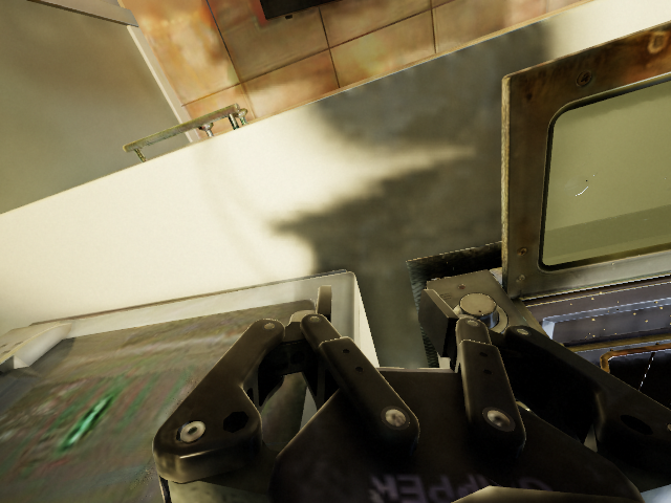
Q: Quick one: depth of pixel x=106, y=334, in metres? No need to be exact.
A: 0.33 m
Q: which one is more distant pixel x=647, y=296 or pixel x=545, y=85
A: pixel x=647, y=296
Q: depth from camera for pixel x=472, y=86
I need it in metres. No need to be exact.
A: 0.23 m
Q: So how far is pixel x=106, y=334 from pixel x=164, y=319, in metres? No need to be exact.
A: 0.07 m
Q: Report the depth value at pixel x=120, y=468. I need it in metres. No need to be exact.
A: 0.18 m
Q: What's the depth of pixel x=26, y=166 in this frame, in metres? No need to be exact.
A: 0.56 m
